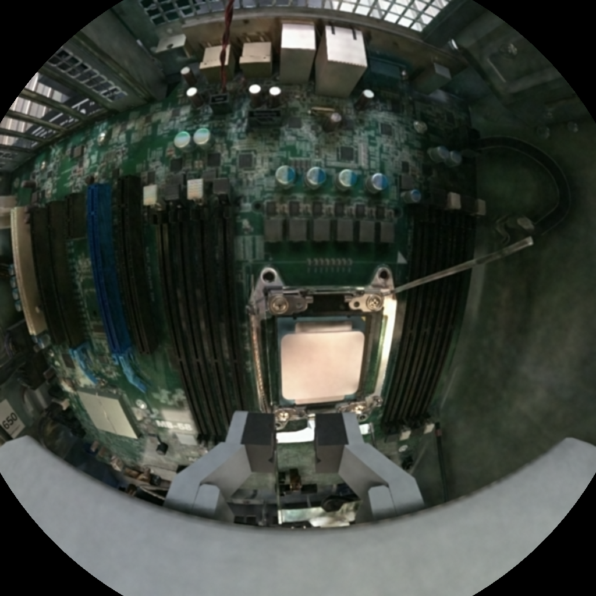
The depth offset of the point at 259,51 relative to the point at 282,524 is -0.105 m.
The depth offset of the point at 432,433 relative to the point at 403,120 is 0.064 m.
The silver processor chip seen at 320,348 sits 0.115 m from the camera.
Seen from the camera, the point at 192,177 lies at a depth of 0.092 m.
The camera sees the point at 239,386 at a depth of 0.125 m.
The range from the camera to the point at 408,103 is 0.087 m.
